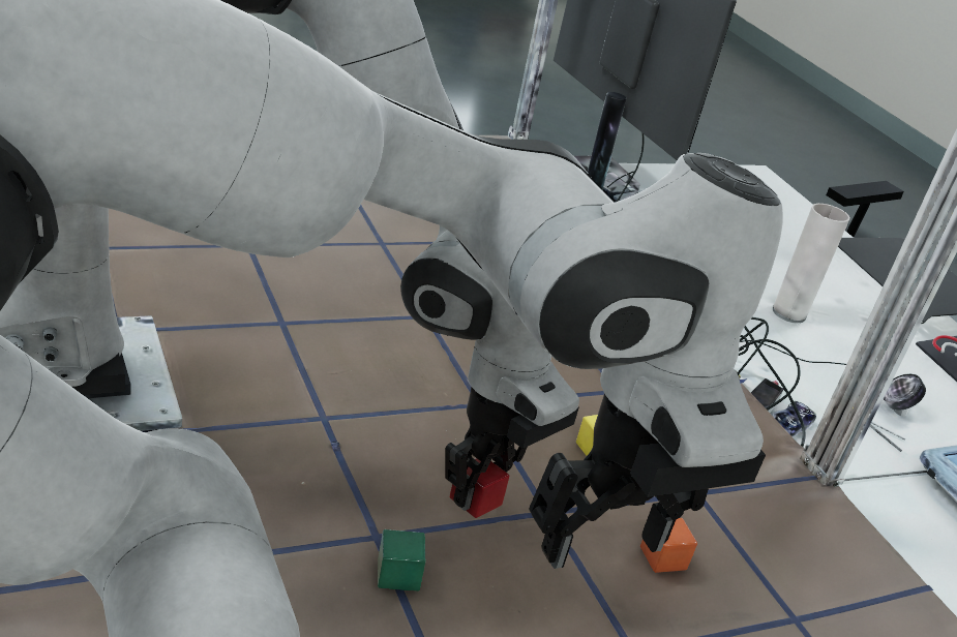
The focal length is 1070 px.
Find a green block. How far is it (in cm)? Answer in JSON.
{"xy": [401, 560], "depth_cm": 122.3}
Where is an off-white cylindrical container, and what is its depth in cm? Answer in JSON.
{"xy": [827, 225], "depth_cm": 205.5}
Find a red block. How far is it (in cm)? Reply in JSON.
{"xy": [482, 497], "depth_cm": 128.7}
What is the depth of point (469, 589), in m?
1.27
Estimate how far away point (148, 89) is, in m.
0.45
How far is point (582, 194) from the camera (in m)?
0.68
